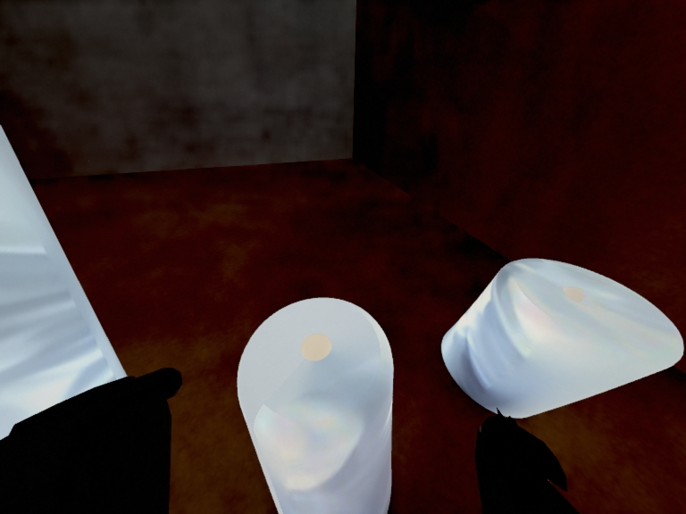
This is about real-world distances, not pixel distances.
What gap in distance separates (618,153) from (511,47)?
15.1 cm

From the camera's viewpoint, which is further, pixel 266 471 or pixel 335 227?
pixel 335 227

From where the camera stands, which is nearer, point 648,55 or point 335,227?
point 648,55

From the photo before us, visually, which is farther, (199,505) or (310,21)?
(310,21)

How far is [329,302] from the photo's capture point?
0.107 metres

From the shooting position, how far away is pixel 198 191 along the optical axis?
46.4 cm

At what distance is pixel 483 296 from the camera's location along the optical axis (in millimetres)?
120

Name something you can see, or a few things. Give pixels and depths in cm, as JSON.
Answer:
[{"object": "white cylinder", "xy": [544, 347], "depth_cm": 8.8}]

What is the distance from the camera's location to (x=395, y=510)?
10.6 centimetres

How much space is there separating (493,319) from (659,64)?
0.688 feet

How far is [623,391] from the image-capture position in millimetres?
149

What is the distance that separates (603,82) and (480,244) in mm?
172

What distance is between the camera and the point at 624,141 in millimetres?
168

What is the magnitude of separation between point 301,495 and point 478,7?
1.427ft

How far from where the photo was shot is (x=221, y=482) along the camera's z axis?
114 mm

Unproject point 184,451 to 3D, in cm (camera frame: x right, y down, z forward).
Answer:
(-8.6, 10.6, 12.3)

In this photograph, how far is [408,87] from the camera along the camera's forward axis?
1.301 ft

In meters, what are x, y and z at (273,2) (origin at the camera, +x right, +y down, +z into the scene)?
(-0.153, -0.564, 0.503)
